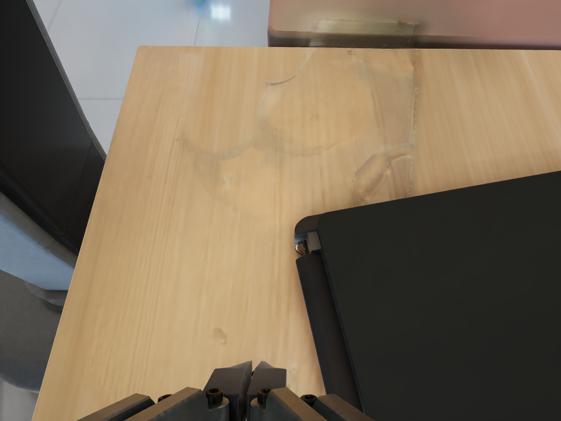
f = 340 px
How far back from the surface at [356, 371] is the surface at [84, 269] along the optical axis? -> 6 centimeters
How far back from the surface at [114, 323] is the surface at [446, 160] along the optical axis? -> 5 centimeters
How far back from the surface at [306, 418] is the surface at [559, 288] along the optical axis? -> 13 centimeters
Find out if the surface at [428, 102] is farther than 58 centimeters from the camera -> nope
